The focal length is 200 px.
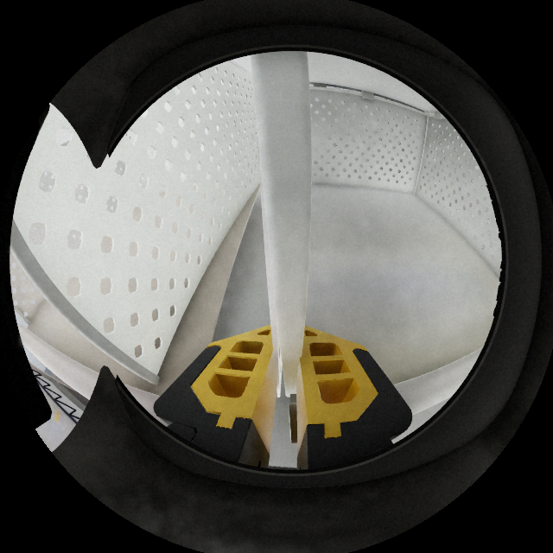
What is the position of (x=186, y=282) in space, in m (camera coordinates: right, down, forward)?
(-0.078, 0.005, 0.157)

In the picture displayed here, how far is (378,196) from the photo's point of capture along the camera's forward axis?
1.096 feet

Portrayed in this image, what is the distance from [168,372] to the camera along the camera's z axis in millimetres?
101

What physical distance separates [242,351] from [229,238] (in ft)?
0.479

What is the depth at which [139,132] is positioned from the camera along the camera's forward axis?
2.59 inches

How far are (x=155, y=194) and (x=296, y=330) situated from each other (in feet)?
0.347

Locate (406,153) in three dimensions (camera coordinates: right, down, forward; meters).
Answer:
(0.292, -0.276, 0.312)

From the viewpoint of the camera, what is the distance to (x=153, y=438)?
10mm

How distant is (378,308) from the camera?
0.465 feet

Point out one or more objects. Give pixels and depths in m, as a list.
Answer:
- basket [432,278]: 0.163 m

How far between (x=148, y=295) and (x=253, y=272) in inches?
5.43

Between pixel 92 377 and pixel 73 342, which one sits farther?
pixel 73 342

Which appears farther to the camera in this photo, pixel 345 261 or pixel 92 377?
pixel 345 261

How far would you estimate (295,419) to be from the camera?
75 millimetres

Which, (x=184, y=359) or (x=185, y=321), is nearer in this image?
(x=184, y=359)

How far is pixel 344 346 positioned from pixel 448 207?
1.293 ft

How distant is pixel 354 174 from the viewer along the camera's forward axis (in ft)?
1.182

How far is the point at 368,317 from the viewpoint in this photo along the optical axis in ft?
0.448
